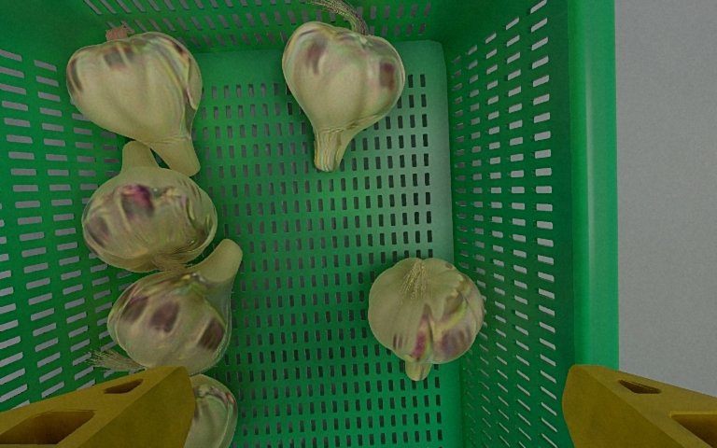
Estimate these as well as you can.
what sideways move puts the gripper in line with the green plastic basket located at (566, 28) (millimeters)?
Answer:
Approximately 70 mm to the right.
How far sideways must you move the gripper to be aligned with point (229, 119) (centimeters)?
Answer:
Something like 8.8 cm to the left.
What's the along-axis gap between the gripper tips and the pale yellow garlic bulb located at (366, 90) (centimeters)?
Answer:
13.6 cm ahead.
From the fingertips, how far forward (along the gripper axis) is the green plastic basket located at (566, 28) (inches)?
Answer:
4.0 in along the approach axis.
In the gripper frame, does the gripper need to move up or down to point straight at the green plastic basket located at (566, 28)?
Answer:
Go up.
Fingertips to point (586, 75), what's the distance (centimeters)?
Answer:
roughly 13.1 cm
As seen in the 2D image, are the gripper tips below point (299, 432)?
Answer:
No.
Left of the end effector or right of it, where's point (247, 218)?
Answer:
Left, judging by the image.
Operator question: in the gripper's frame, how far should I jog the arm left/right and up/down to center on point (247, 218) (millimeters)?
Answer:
It's 78 mm to the left and 33 mm down in the gripper's frame.
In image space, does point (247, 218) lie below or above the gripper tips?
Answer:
Point (247, 218) appears above the gripper tips in the 2D image.
